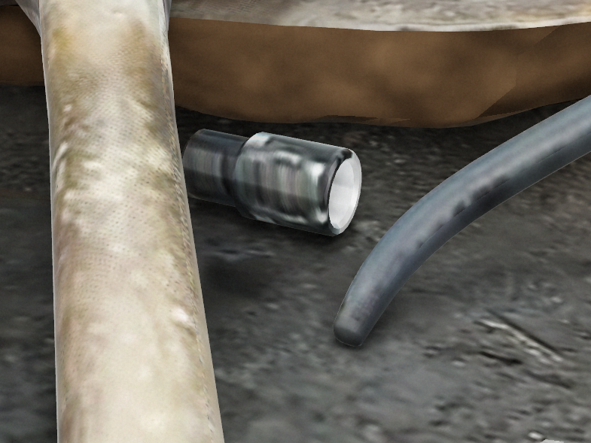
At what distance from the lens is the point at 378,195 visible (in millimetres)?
433

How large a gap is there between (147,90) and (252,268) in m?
0.058

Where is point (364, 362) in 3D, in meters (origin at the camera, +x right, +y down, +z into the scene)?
(0.014, 0.029, 0.364)

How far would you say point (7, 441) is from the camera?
33.4cm

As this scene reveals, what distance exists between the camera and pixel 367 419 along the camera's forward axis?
346 millimetres

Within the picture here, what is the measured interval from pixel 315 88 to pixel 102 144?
0.297 feet

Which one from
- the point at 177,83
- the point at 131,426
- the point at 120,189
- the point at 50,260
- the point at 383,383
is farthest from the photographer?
the point at 177,83

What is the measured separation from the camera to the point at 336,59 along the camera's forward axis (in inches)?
16.41

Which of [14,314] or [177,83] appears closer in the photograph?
[14,314]

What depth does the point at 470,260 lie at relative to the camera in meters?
0.407

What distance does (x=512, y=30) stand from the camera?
0.407 m

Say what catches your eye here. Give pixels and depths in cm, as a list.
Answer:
- grey pliers [589, 129]: 38.6 cm
- silver metal socket [232, 174]: 41.1 cm

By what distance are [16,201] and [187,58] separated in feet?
0.181

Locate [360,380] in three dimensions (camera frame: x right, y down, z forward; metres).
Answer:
(0.013, 0.032, 0.358)

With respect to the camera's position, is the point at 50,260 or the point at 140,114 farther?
the point at 50,260

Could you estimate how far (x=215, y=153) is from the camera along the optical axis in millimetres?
415

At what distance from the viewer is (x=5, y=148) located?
0.457 metres

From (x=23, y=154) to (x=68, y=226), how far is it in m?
0.128
